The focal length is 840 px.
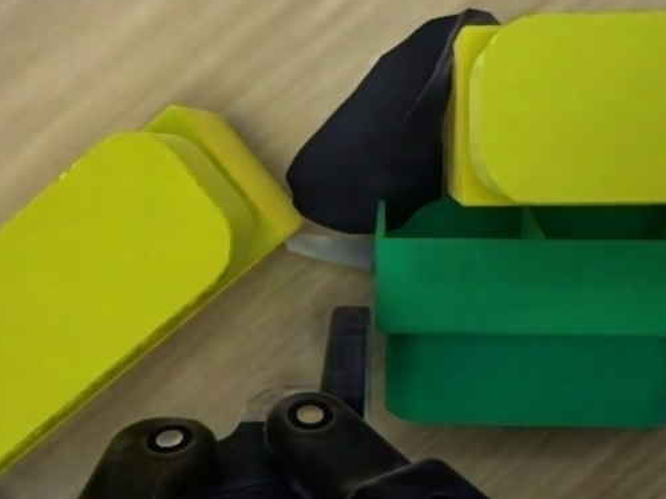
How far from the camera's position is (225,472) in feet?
0.372

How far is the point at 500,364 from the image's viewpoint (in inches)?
6.34

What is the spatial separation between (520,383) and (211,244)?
68 mm

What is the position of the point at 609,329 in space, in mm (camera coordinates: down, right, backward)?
(15, 52, -156)

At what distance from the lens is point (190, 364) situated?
7.68 inches

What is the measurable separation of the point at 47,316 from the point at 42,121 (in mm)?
71

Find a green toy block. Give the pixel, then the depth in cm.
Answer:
(508, 337), 15.9 cm

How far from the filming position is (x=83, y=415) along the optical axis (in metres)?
0.198

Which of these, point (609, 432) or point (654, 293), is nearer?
point (654, 293)

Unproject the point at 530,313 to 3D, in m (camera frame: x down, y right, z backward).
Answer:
(0.012, 0.037, -0.156)

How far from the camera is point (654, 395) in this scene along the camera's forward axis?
161 mm

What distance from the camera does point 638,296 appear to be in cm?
15.3

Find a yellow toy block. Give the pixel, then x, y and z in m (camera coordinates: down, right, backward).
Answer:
(14, 337), at (0.014, -0.051, -0.136)

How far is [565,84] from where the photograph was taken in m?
0.124

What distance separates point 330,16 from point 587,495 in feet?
0.402

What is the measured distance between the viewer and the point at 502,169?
0.413ft

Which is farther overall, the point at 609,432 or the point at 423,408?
the point at 609,432

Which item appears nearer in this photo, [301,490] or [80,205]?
[301,490]

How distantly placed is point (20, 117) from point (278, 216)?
0.071 meters
